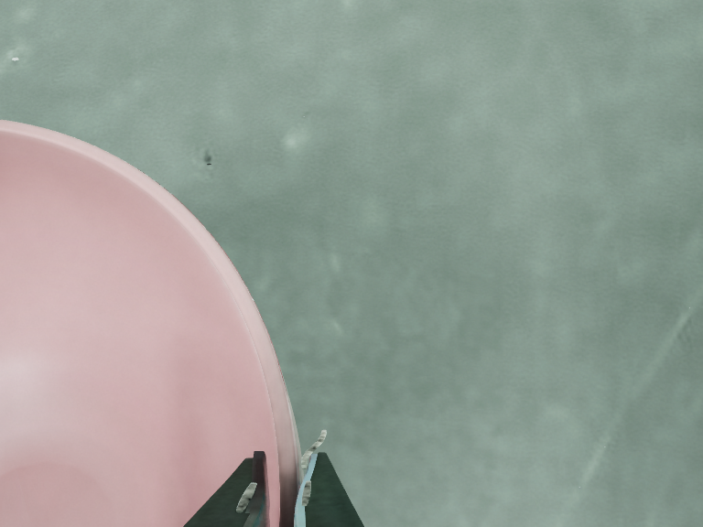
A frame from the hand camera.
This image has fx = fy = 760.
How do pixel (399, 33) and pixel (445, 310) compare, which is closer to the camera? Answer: pixel (445, 310)
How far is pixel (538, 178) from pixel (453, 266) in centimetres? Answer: 5.3 centimetres
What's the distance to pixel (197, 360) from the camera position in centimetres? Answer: 16.8 centimetres
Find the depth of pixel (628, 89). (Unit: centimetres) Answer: 32.8 centimetres
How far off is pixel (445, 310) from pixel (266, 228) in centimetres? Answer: 8.2 centimetres
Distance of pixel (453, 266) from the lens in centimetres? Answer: 30.0 centimetres
